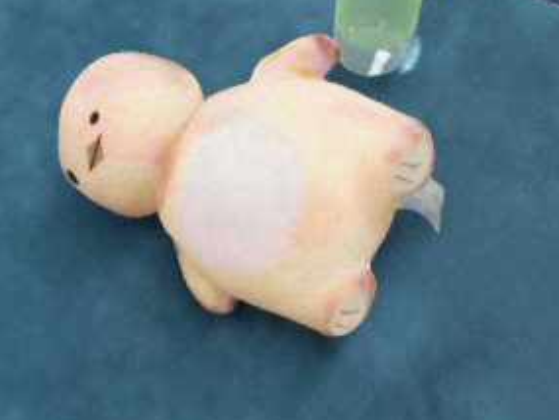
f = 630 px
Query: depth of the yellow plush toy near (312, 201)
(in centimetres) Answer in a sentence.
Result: From the lens, the yellow plush toy near (312, 201) is about 29.5 cm away.
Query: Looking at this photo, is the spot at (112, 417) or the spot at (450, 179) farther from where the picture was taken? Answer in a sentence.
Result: Between the spot at (450, 179) and the spot at (112, 417), the one that lies farther from the camera is the spot at (450, 179).
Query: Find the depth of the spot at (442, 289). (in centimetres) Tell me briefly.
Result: The camera depth at the spot at (442, 289) is 38.2 cm.
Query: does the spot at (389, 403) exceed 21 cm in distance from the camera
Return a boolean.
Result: True
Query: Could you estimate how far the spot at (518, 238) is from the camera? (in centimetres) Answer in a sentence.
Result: The camera is separated from the spot at (518, 238) by 39.4 cm.
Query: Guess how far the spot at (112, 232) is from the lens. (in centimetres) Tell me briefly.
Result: The spot at (112, 232) sits 40.8 cm from the camera.
